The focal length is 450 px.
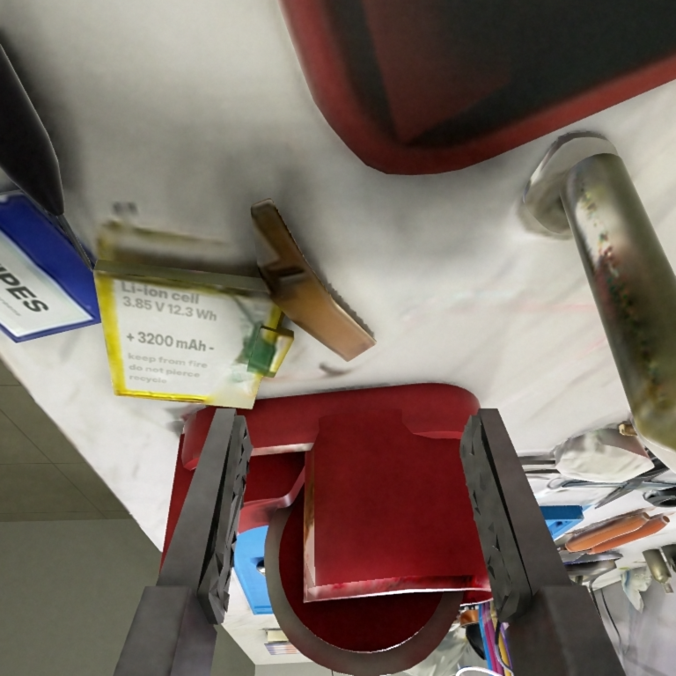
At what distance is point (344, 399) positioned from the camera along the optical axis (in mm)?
220

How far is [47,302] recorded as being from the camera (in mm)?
165

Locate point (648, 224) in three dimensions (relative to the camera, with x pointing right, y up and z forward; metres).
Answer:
(0.080, 0.029, 0.117)

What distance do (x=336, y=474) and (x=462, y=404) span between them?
0.070 m

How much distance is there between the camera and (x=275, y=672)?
1.414m

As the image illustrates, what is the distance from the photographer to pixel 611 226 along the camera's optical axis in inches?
4.60

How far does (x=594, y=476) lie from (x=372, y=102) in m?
0.265

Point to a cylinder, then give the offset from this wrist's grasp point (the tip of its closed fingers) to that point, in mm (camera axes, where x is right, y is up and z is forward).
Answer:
[567, 186], offset (63, 67, 23)

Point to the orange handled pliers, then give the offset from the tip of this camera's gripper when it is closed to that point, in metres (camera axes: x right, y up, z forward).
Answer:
(593, 537), offset (0.231, -0.160, 0.306)

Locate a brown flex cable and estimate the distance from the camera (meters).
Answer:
[303, 291], 0.157 meters

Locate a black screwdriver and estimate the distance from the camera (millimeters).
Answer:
(21, 152), 110 millimeters

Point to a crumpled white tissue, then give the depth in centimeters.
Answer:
[618,460], 26.4 centimeters

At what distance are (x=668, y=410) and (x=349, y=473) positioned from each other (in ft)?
0.414

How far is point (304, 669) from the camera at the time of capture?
4.671ft

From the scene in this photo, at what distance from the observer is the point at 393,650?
17.9 cm

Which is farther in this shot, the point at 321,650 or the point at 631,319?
the point at 321,650

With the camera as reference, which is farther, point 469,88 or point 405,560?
point 405,560

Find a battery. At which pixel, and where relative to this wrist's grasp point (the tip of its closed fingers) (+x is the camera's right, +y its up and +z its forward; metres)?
(159,315), offset (-0.068, 0.031, 0.053)

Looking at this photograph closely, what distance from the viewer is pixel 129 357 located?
7.11 inches

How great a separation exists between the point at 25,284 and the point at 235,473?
0.385ft

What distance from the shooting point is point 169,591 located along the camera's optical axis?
7.1cm

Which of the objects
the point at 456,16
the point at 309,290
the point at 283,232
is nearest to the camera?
the point at 456,16

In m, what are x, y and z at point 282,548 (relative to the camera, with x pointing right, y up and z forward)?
(-0.025, -0.095, 0.203)
